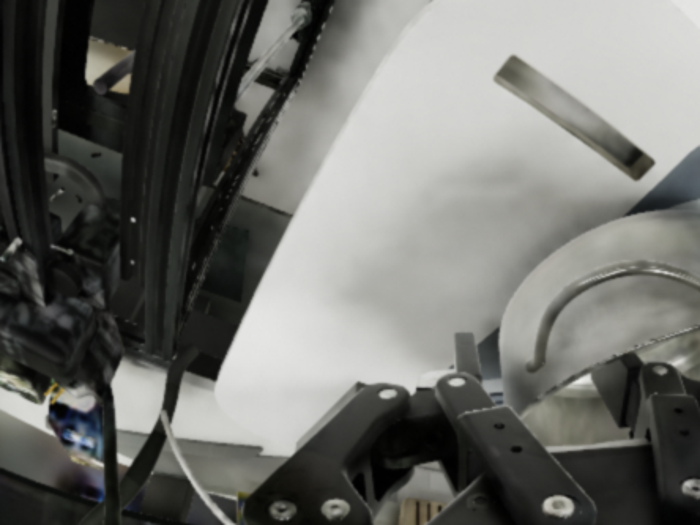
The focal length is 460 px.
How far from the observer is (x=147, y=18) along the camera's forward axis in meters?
0.152

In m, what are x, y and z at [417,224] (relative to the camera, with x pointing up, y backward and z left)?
(0.012, -0.147, -0.021)

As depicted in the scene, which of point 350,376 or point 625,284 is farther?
point 350,376

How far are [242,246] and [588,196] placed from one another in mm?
828

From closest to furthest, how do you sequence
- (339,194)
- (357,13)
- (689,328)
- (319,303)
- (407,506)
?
1. (689,328)
2. (339,194)
3. (319,303)
4. (407,506)
5. (357,13)

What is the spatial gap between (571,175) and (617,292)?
39 millimetres

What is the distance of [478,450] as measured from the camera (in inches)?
3.32

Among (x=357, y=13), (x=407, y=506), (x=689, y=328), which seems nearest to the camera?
(x=689, y=328)

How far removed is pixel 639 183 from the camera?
12.2 cm

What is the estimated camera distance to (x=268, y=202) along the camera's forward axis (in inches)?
32.35

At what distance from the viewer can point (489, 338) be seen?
7.25 inches

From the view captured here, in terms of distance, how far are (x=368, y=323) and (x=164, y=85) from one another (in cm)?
12.9

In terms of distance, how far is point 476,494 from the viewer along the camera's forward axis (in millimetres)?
77

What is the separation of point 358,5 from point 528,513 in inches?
24.80

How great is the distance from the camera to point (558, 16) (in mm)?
93

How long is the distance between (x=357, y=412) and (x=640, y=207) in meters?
0.109

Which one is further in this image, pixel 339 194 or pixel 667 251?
pixel 339 194

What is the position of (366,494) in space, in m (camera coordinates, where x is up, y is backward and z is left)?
(-0.054, -0.099, -0.002)

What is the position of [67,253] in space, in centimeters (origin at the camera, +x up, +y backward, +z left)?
(0.4, -21.7, 15.2)

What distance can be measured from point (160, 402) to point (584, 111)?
1.281 feet

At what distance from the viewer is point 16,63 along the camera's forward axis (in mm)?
129

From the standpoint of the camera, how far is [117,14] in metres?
0.520

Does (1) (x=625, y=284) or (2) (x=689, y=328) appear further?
(1) (x=625, y=284)
